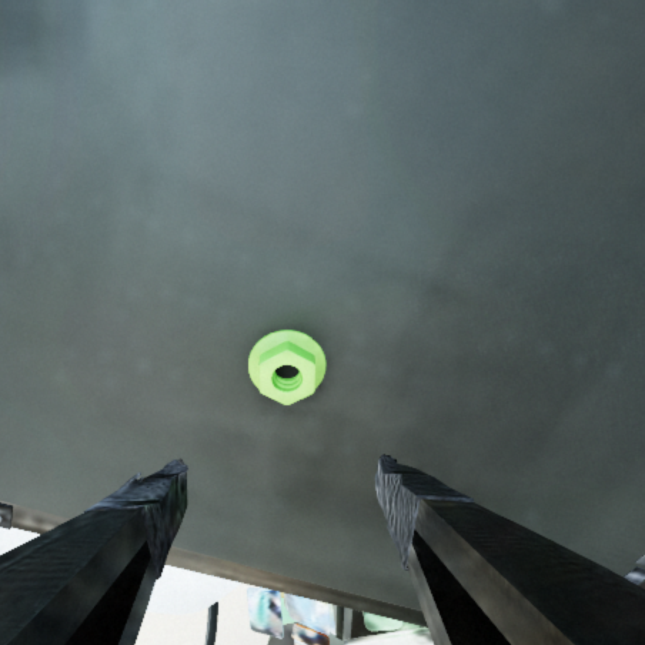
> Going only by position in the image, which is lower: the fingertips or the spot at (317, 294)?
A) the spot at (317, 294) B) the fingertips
B) the fingertips
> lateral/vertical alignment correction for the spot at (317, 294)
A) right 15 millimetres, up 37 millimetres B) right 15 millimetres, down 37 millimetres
A) right 15 millimetres, up 37 millimetres
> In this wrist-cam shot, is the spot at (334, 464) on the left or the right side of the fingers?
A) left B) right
B) right
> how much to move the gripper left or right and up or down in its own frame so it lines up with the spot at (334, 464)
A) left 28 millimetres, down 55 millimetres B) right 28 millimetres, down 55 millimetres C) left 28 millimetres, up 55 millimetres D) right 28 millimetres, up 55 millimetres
B) right 28 millimetres, down 55 millimetres
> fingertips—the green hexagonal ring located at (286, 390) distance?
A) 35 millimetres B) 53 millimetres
B) 53 millimetres
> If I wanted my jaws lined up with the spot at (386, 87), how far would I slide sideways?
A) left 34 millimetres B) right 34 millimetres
B) right 34 millimetres
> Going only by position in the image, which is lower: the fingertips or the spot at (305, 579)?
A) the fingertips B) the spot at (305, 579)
B) the spot at (305, 579)
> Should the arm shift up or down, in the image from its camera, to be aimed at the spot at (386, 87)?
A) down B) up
B) up
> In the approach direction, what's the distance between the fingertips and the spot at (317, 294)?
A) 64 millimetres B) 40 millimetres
A) 64 millimetres
